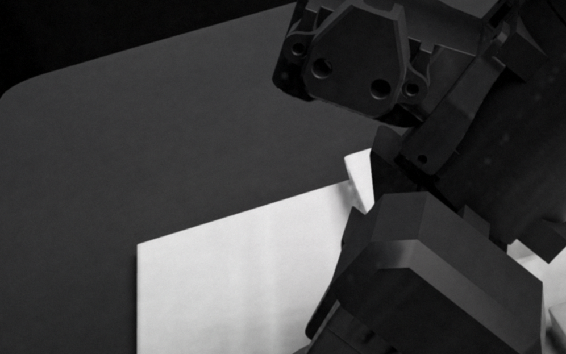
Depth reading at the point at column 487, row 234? 46.9 cm
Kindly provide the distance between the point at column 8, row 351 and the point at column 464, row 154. 31.3 cm
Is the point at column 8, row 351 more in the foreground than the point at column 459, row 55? no
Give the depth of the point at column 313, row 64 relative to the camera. 45.4 cm
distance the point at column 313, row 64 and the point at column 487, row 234 7.5 cm
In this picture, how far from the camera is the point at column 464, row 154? 47.3 cm
